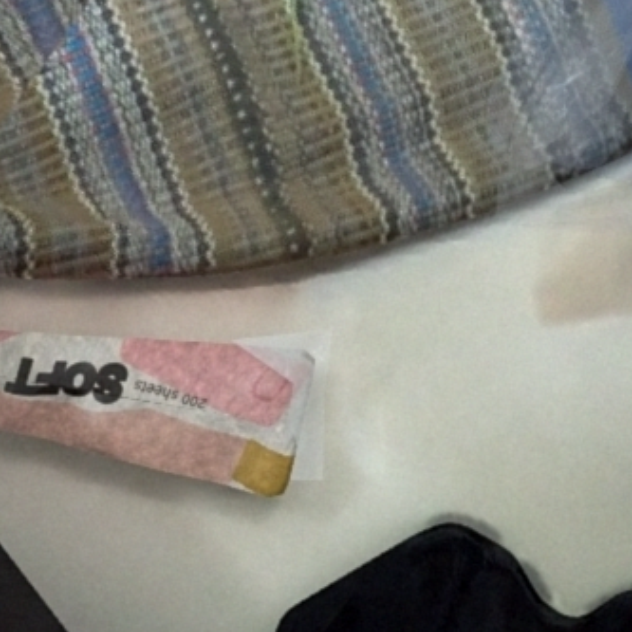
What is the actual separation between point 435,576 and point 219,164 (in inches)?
9.33

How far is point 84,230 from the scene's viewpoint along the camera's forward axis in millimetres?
999

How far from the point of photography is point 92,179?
3.310 ft

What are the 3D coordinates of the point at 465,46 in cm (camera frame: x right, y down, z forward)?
(7.9, -14.2, 103.6)

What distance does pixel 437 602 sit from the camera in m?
0.954

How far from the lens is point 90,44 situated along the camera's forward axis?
1.027 meters

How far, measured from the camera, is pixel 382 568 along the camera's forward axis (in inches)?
38.24

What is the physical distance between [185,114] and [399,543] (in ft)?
0.814

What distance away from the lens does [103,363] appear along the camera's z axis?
3.146ft

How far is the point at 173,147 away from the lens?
101.6 cm

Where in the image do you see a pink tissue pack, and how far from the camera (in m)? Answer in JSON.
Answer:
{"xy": [209, 433], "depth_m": 0.955}

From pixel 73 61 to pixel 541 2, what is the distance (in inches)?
9.83

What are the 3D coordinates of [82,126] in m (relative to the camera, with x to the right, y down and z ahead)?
(-0.122, -0.099, 1.019)

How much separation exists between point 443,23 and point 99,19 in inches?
7.15

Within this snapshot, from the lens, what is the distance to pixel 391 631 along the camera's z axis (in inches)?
37.65
